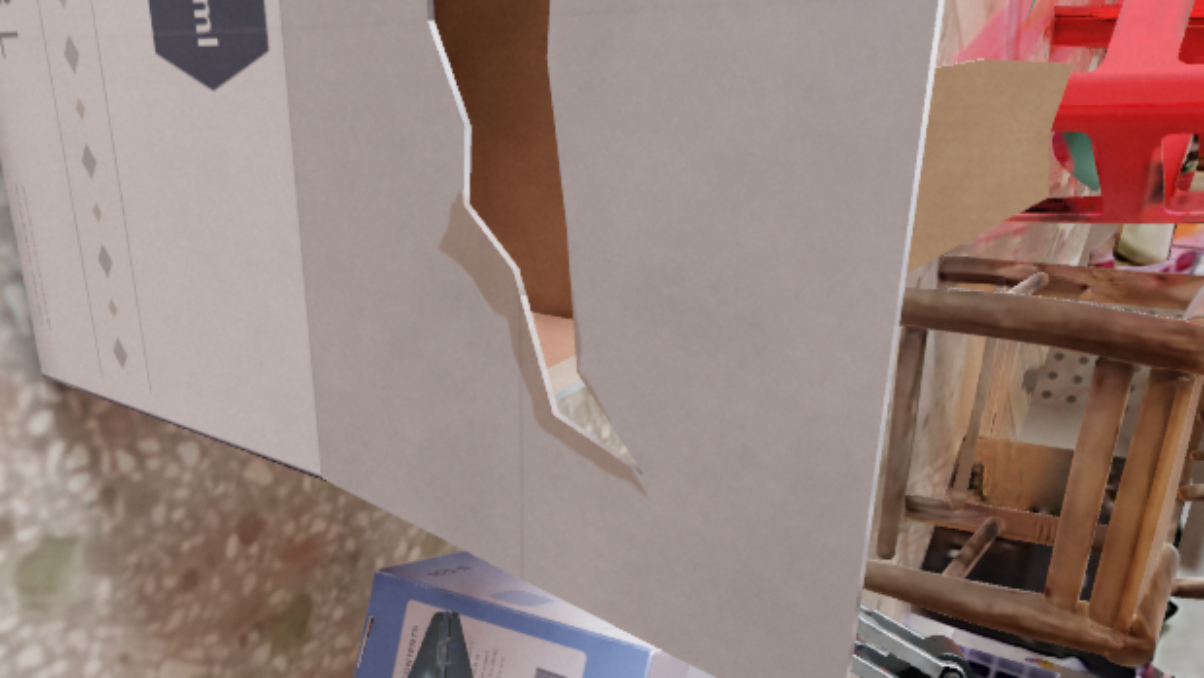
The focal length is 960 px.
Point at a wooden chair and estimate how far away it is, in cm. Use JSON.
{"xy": [1170, 465], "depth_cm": 91.8}
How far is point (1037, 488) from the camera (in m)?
1.48
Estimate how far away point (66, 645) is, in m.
0.39
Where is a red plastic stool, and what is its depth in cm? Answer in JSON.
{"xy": [1160, 76], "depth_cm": 100.2}
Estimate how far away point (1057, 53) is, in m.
1.48
